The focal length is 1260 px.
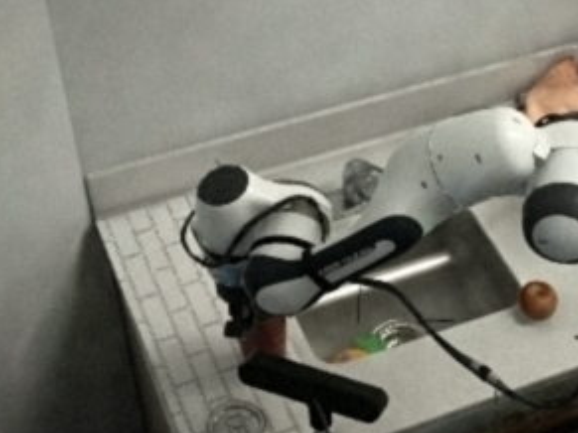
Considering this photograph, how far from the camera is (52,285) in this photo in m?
2.262

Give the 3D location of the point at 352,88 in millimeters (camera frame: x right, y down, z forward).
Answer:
(117, -236, 2316)

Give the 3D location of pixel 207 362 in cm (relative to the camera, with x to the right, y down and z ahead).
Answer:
(-12.9, 23.3, 205.4)

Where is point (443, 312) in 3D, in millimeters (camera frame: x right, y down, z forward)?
(283, 176, 2304)

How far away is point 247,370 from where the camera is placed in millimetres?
1469

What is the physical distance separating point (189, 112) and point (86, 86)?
0.200m

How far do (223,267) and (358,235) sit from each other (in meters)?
0.257

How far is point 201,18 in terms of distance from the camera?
2.090 metres

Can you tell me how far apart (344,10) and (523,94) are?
1.513ft

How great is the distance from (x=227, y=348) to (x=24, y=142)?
1.516ft

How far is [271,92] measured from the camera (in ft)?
7.394

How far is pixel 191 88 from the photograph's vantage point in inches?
86.00

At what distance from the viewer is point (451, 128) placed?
1.484m

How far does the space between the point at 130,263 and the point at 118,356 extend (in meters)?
0.433

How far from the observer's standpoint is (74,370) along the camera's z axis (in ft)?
7.996

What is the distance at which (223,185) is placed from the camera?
64.33 inches

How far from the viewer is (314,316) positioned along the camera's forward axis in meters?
2.311
